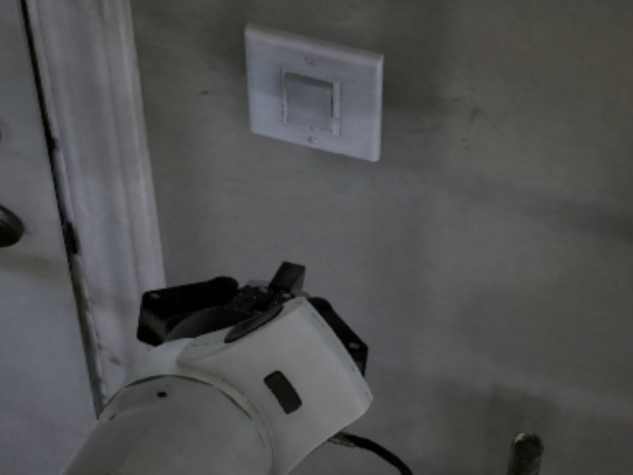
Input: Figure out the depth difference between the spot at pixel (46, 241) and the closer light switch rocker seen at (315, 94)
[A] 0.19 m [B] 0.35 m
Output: B
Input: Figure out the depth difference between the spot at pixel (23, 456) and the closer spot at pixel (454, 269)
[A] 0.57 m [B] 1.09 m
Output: A
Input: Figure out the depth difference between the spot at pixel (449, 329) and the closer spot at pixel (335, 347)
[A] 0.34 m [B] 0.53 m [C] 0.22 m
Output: B
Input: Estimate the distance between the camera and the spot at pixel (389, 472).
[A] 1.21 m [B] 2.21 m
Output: B
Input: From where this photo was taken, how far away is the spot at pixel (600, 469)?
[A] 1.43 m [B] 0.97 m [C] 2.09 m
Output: C
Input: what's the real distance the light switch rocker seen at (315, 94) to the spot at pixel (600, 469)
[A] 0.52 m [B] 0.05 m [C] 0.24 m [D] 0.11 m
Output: A
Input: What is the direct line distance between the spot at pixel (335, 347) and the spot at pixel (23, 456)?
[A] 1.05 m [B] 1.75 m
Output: A
